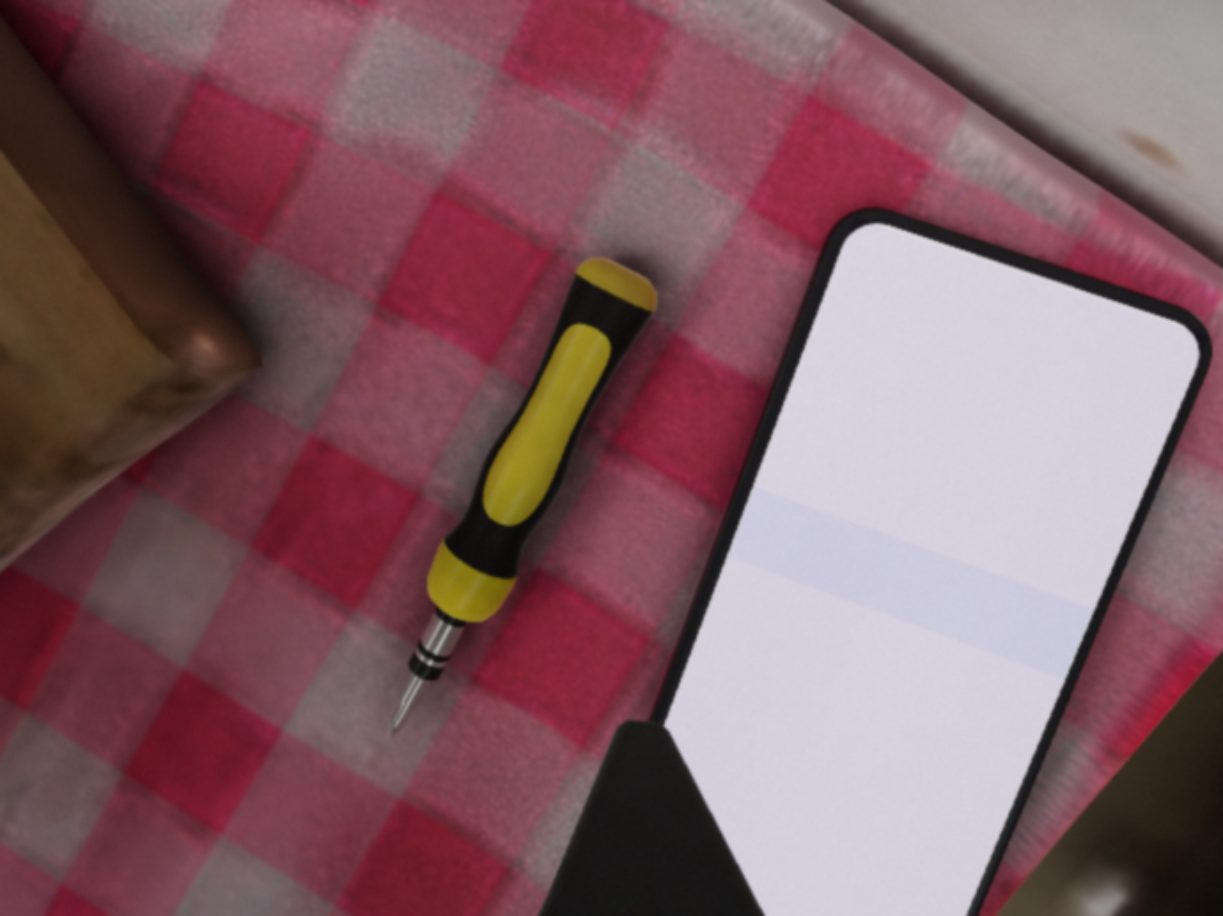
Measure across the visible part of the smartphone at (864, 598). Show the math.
Physical size ≈ 7.9 cm
Edges: (712, 540), (1077, 680)
Size in pixels = √((1077 − 712)² + (680 − 540)²) = 391 px
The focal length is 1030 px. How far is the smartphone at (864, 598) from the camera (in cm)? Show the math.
Distance = focal length × physical size ÷ size in pixels = 1030 × 7.9 ÷ 391 = 20.8 cm
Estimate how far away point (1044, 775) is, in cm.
22.1
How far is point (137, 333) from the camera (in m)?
0.196
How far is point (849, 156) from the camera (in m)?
0.209
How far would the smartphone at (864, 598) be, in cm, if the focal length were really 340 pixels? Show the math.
Distance = focal length × physical size ÷ size in pixels = 340 × 7.9 ÷ 391 = 6.9 cm
